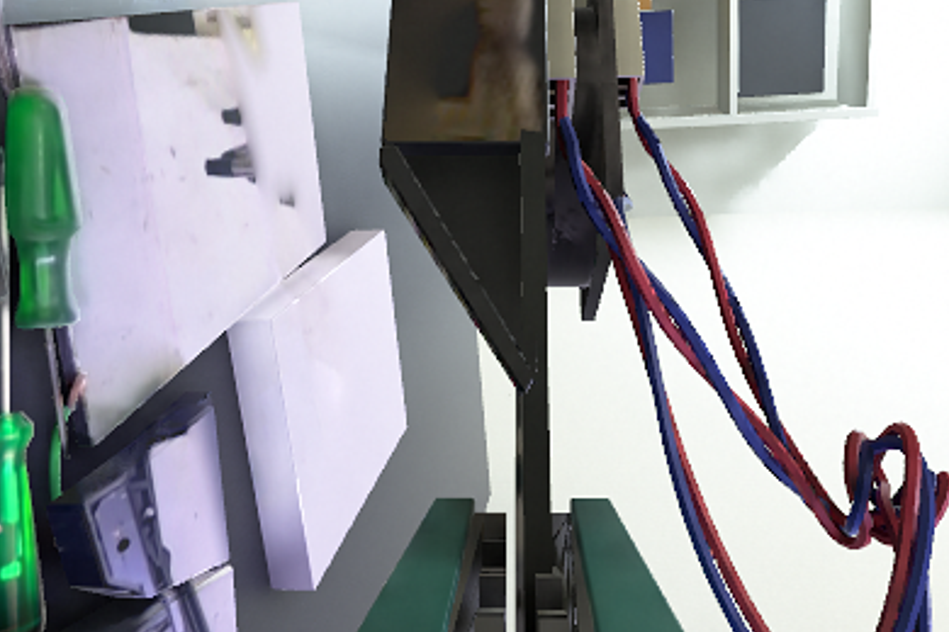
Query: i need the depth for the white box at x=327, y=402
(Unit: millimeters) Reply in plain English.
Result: I'd say 556 mm.
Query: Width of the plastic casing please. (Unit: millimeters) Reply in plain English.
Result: I'd estimate 65 mm.
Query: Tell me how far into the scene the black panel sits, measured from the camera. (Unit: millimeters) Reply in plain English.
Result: Estimated at 75 mm.
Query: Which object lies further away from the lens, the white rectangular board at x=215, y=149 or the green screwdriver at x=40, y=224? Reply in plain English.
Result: The white rectangular board is the farther one.
